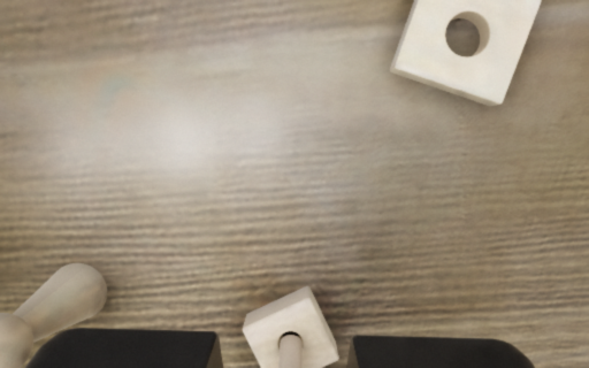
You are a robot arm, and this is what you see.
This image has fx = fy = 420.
- depth to pixel <275, 28>: 17.1 cm
- depth to pixel <425, 188>: 17.7 cm
- depth to pixel <460, 7>: 16.1 cm
